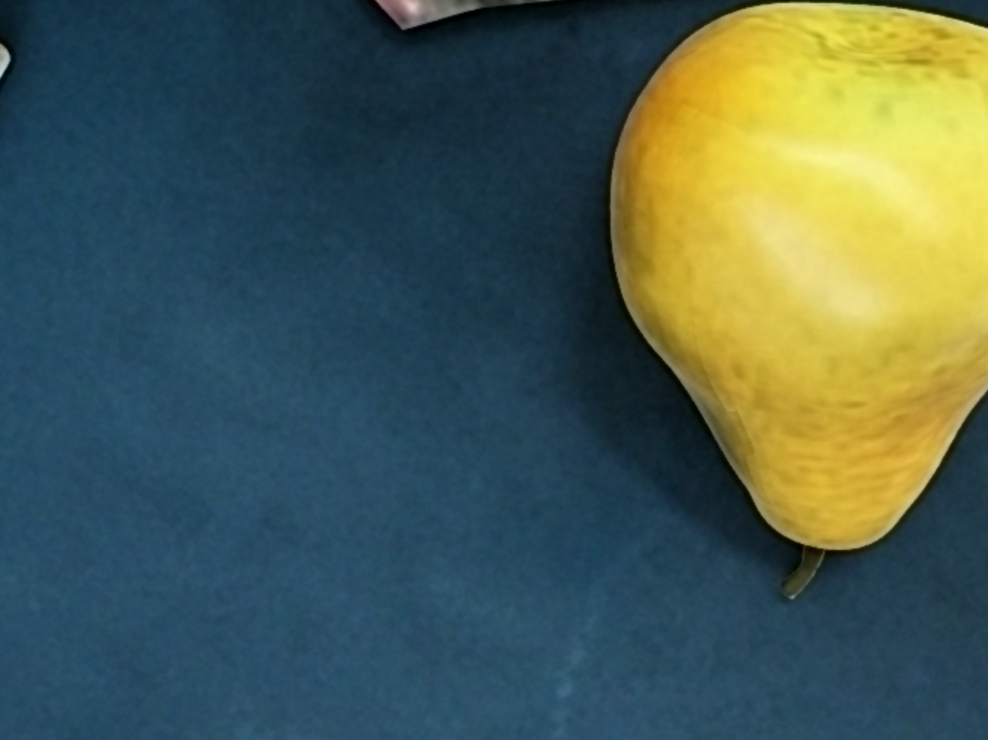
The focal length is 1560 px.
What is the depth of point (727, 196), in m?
0.213
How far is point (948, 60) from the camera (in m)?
0.224
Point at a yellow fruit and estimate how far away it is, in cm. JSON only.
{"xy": [911, 213], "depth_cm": 21.3}
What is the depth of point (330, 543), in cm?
29.2
